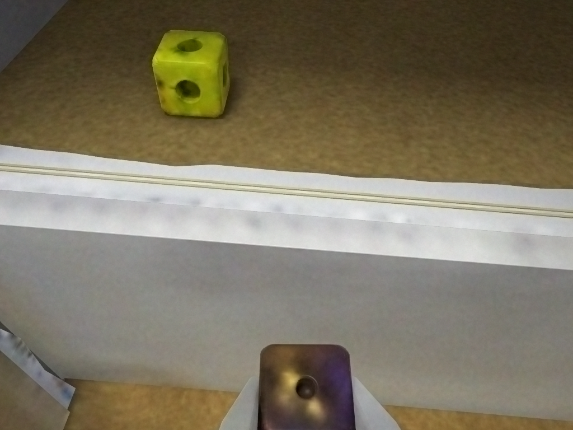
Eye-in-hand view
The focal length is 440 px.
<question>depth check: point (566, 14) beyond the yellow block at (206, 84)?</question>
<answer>Yep</answer>
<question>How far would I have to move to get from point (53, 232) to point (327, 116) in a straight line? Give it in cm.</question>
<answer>16 centimeters</answer>
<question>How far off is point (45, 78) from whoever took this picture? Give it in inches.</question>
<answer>11 inches</answer>
